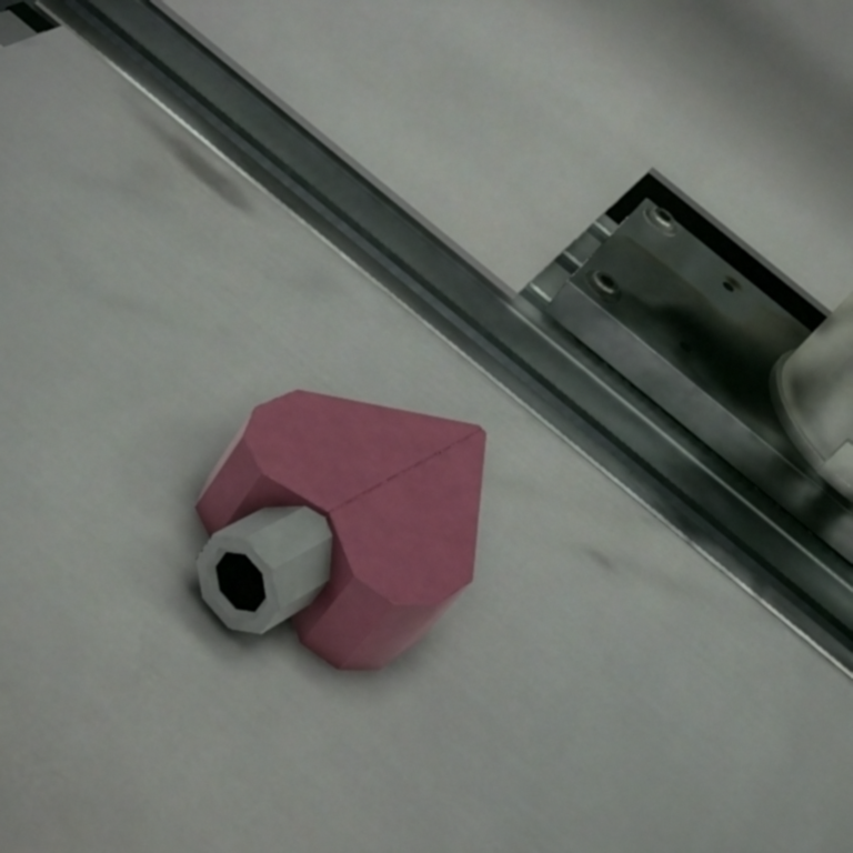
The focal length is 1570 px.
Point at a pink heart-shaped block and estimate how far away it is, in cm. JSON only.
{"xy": [317, 520], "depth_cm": 31.5}
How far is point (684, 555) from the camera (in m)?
0.414
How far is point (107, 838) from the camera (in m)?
0.269
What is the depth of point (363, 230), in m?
0.476
